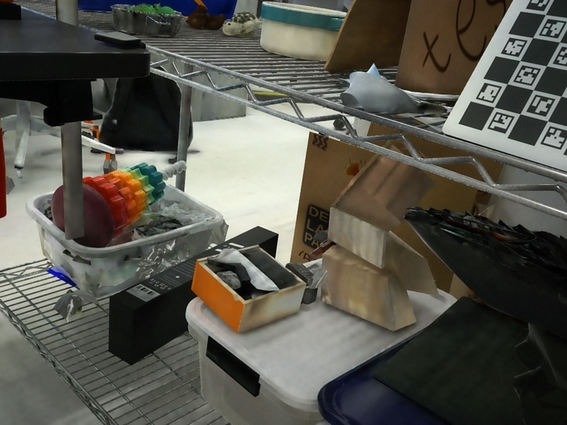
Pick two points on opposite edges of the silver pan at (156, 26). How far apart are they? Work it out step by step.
Actual size ≈ 8.9 cm
Opposite edges: (113, 16), (180, 25)
Size in pixels = sqrt((180 - 113)^2 + (25 - 16)^2) = 68 px
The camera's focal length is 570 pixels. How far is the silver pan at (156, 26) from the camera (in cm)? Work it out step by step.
Depth = focal length * actual size / size in pixels = 570 * 8.9 / 68 = 74.6 cm
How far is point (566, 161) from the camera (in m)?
0.378
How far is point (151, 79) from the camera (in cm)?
251.1
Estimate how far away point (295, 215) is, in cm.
213.1
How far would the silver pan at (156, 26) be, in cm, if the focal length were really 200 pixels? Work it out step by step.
Depth = focal length * actual size / size in pixels = 200 * 8.9 / 68 = 26.2 cm
